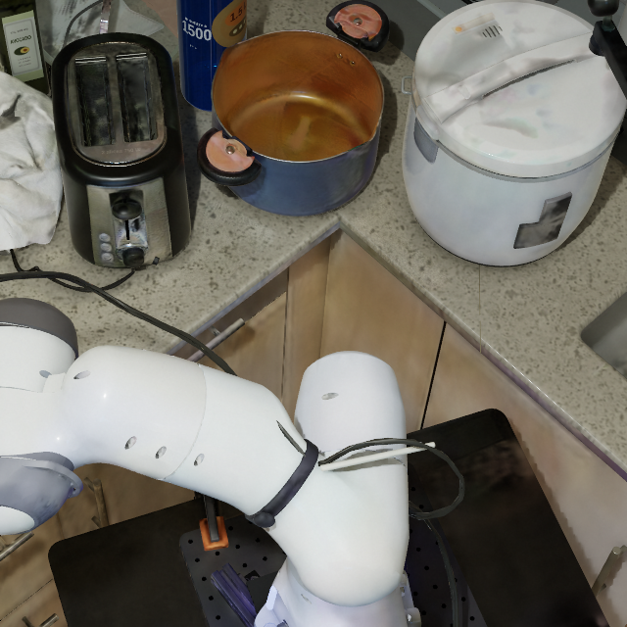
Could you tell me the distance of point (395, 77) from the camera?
6.907ft

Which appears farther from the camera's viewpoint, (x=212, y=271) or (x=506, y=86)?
(x=212, y=271)

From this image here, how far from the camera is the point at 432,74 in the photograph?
1.782 meters

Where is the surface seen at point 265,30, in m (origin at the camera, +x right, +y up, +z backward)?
(-0.069, 0.409, -2.142)

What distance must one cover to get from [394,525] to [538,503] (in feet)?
1.707

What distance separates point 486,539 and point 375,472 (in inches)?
18.79

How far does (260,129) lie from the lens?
203.9 centimetres

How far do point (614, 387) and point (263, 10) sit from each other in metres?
0.766

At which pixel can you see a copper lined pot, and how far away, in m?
(318, 128), 2.044 m

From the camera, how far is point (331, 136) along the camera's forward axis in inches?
80.23

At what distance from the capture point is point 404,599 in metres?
1.703

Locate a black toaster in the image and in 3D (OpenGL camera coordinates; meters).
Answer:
(112, 211), at (-0.242, 0.123, -1.783)

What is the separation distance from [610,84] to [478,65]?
161 mm

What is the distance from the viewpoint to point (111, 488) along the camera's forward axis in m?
2.111

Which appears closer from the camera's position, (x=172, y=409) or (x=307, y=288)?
(x=172, y=409)

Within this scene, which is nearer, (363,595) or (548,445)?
(363,595)

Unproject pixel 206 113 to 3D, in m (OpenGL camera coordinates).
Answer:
(-0.149, 0.278, -2.056)

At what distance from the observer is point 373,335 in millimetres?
2166

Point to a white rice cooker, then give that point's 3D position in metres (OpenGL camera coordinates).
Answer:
(519,168), at (0.241, 0.169, -1.734)

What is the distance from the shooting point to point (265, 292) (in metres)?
2.048
